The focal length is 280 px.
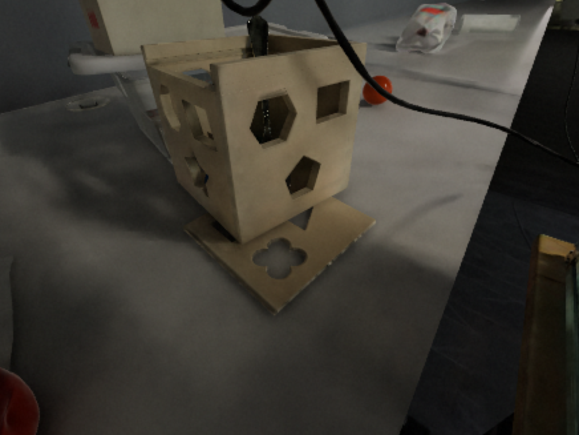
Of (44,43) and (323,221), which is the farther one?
(44,43)

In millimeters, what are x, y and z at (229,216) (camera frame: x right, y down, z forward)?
(-52, -2, 238)

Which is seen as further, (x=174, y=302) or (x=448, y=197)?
(x=448, y=197)

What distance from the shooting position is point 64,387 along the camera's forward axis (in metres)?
0.17

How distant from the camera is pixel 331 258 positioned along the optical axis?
0.23m

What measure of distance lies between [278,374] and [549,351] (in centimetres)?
31.8

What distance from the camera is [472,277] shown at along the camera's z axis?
1.54 metres

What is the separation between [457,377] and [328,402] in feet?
4.30

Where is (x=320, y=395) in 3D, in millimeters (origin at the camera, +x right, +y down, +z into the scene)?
(17, 100, 166)

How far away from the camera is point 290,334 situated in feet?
0.63

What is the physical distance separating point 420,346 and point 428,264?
7.5 cm

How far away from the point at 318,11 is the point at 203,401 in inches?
53.21

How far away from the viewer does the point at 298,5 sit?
39.63 inches

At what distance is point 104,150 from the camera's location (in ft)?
1.28

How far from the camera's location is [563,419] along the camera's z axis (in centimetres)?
26.9

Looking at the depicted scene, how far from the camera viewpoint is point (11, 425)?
132 millimetres

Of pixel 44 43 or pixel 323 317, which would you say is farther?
pixel 44 43
